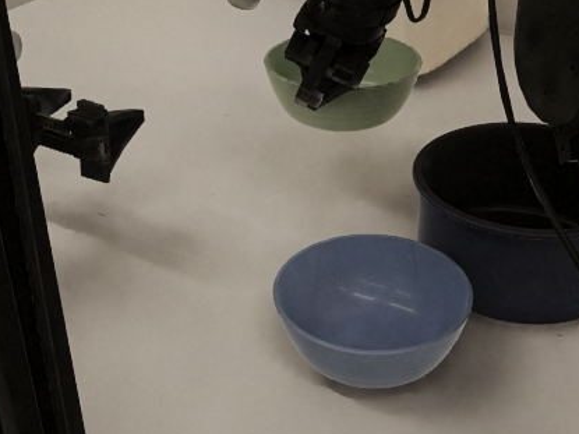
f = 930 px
<question>Camera distance of the blue bowl @ <369, 289>?
A: 70.1 cm
B: 143.3 cm</question>
<answer>A: 70.1 cm</answer>
<question>farther from camera: the point at <246, 391> than the point at <230, 242>?
A: Yes
B: No</question>
<answer>B: No</answer>
<question>In this picture, how far from the camera is the point at <502, 300>?
A: 198.2 cm
B: 115.9 cm
C: 67.8 cm</question>
<answer>C: 67.8 cm</answer>
<question>quick check: the point at <377, 331> or the point at <7, 38> closer to cam?
A: the point at <7, 38>
B: the point at <377, 331></question>
<answer>A: the point at <7, 38></answer>
<question>Taking the point at <350, 76> as the closer one, how much farther is the point at <399, 207>?
A: 15.5 cm
B: 30.6 cm
C: 4.0 cm
D: 7.9 cm</question>
<answer>A: 15.5 cm</answer>
<question>Report the point-to-point distance between the blue bowl @ <369, 289> and the point at <399, 207>.
A: 27.8 cm
B: 15.3 cm</question>
<answer>B: 15.3 cm</answer>
